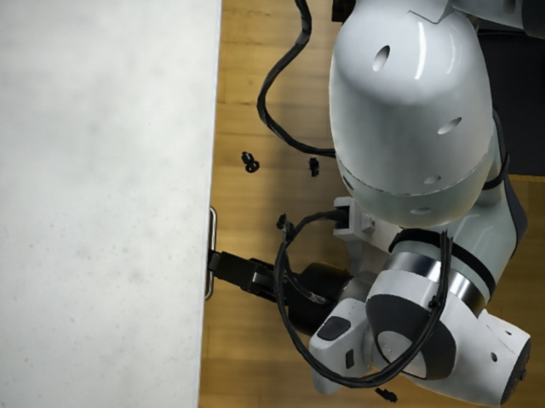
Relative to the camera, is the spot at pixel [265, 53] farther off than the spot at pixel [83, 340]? yes
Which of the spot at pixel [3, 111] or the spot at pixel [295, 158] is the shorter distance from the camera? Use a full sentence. Looking at the spot at pixel [3, 111] and the spot at pixel [295, 158], what sits nearer the lens is the spot at pixel [3, 111].
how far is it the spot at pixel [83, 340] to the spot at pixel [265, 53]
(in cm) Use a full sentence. The distance of the spot at pixel [83, 340] from the spot at pixel [265, 53] is about 108 centimetres.
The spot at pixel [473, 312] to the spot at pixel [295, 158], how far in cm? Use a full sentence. distance from the spot at pixel [473, 312] to the spot at pixel [295, 158] is roughly 106 centimetres
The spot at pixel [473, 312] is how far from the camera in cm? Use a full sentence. Measured from the camera, the spot at pixel [473, 312] is 97 centimetres away.
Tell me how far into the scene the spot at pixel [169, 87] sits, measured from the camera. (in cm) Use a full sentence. Measured from the camera, the spot at pixel [169, 87] is 113 centimetres away.
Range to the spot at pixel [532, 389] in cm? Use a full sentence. From where the picture was taken, the spot at pixel [532, 389] is about 192 centimetres away.
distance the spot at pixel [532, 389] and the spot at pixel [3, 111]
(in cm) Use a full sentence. The spot at pixel [532, 389] and the spot at pixel [3, 111] are 115 centimetres apart.
